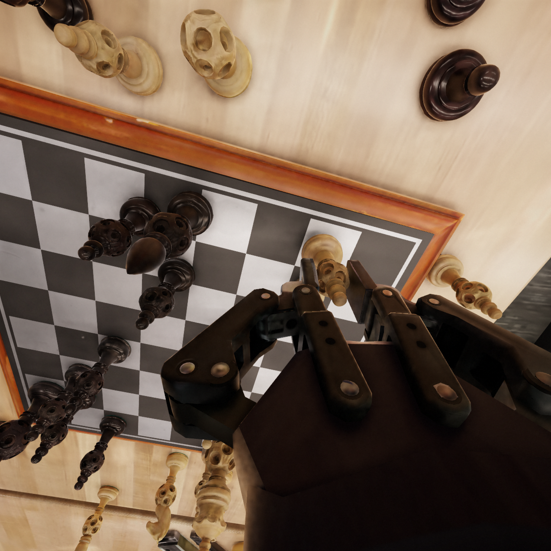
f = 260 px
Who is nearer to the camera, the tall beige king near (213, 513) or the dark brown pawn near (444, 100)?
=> Closer: the dark brown pawn
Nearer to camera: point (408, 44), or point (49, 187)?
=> Point (408, 44) is the nearer one.
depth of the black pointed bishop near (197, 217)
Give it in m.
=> Roughly 0.179 meters from the viewpoint.
